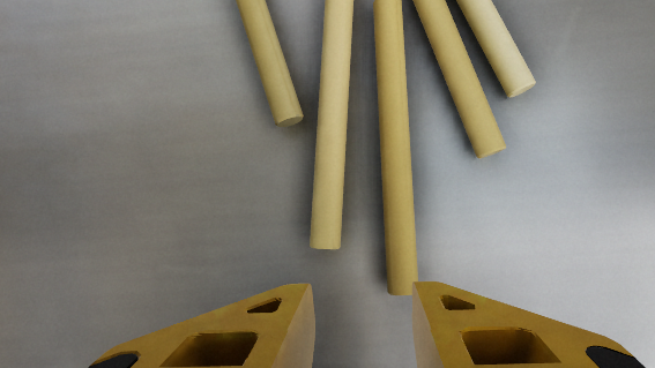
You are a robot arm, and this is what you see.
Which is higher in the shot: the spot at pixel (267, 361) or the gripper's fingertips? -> the gripper's fingertips
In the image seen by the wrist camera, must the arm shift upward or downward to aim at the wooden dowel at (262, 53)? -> up
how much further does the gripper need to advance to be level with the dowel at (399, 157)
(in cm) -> 5 cm
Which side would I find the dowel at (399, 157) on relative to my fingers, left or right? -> right
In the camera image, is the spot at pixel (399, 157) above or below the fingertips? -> above
